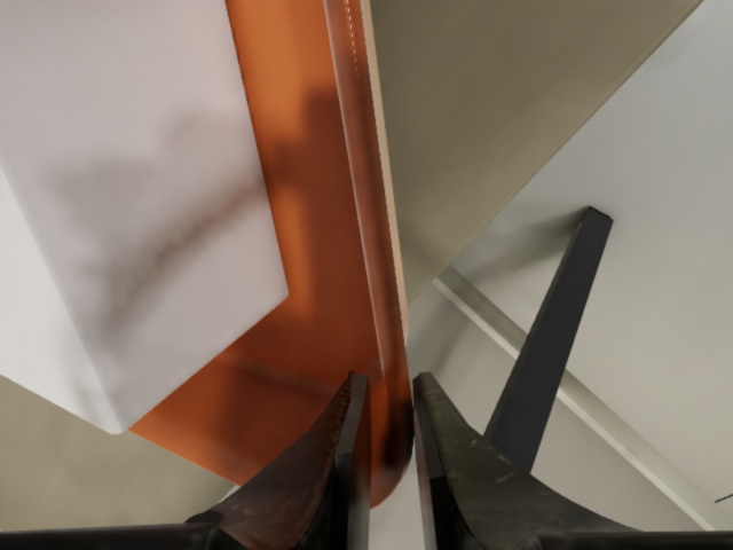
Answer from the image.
[request] Next, the distance between pixel (84, 156) and pixel (569, 458). (in meters) Roughly is fine.
[reply] Estimated: 1.01 m.
[request] Next, the distance between pixel (377, 438) and pixel (20, 490). (in meters) Roughly is fine.
[reply] Estimated: 0.43 m.
[request] Next, the distance between pixel (183, 132) and pixel (623, 376). (in meters) Roughly is fine.
[reply] Estimated: 1.08 m.
[request] Which is more close to camera, pixel (84, 156) or pixel (20, 490)?
[reply] Pixel (84, 156) is closer to the camera.
